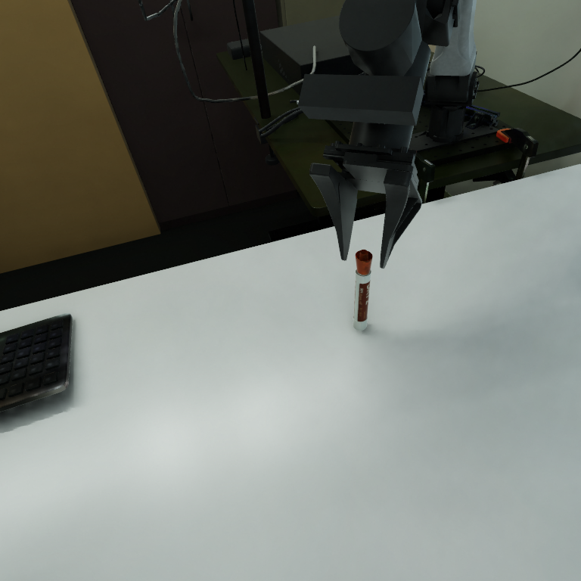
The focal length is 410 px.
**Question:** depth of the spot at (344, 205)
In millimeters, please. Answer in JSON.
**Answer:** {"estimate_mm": 415}

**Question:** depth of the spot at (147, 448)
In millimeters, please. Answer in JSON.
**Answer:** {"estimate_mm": 428}

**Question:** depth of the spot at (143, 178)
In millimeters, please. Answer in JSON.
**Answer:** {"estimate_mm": 2041}

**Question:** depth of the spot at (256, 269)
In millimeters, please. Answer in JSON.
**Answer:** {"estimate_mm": 620}

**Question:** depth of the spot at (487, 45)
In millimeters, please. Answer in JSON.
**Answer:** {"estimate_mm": 1528}

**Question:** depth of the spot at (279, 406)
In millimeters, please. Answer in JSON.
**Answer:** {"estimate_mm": 446}

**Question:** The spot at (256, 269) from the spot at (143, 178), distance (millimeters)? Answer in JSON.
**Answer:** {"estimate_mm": 1662}

